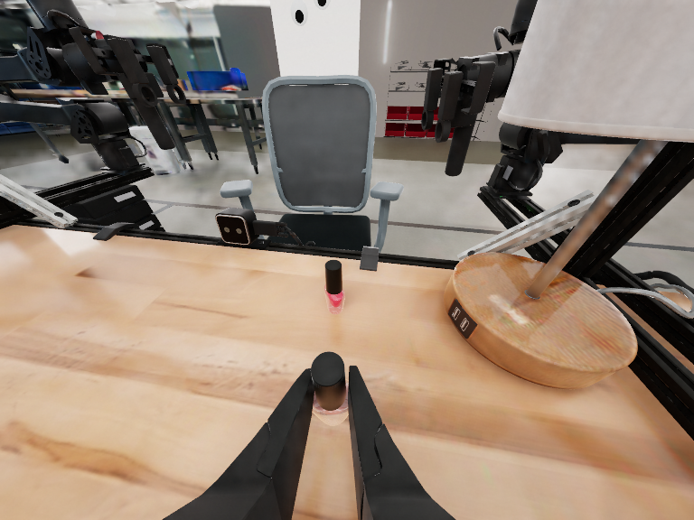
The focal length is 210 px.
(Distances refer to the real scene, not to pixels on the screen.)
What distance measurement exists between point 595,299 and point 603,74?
20.3cm

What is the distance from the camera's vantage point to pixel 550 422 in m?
0.15

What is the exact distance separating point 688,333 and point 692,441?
100mm

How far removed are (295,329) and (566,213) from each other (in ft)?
0.98

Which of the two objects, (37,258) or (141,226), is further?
(141,226)

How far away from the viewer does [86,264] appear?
276 mm

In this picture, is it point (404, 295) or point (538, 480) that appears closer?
point (538, 480)

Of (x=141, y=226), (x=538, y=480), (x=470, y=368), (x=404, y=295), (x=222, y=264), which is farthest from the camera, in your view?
(x=141, y=226)

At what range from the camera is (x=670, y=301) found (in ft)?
0.58

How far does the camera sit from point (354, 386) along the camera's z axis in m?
0.09

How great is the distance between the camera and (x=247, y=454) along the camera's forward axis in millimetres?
64

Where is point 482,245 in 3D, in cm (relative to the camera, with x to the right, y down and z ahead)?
(17.1, -1.9, 26.1)

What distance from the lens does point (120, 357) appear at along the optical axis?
179 mm

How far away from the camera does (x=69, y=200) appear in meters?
0.42

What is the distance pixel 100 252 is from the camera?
0.971 feet

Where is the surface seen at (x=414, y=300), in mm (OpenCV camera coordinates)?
(76, 45, 231)

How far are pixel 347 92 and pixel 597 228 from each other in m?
0.97
